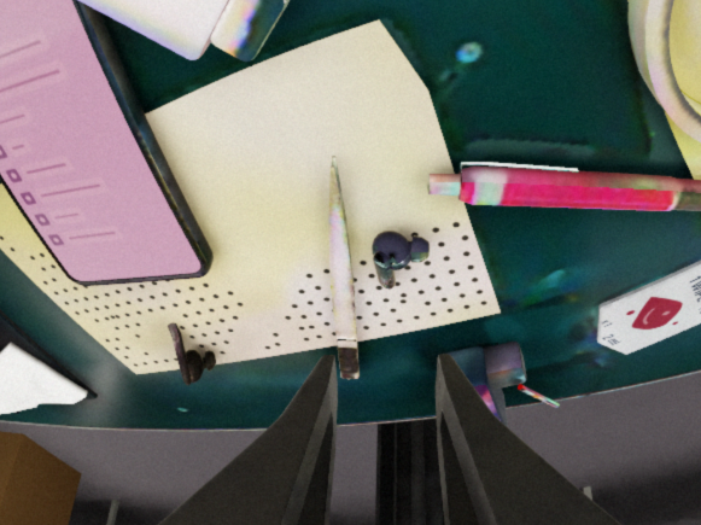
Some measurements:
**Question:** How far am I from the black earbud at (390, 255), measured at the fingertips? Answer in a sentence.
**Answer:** The Euclidean distance from the gripper fingertips to the black earbud at (390, 255) is 0.060 m.

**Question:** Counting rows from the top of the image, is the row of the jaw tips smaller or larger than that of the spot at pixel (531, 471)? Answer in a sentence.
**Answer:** The row number is smaller for the jaw tips.

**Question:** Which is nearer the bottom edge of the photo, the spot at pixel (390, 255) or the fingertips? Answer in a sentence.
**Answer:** The fingertips are closer to the bottom edge than the spot at pixel (390, 255).

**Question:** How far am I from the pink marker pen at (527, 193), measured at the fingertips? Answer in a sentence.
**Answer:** The Euclidean distance from the gripper fingertips to the pink marker pen at (527, 193) is 0.076 m.

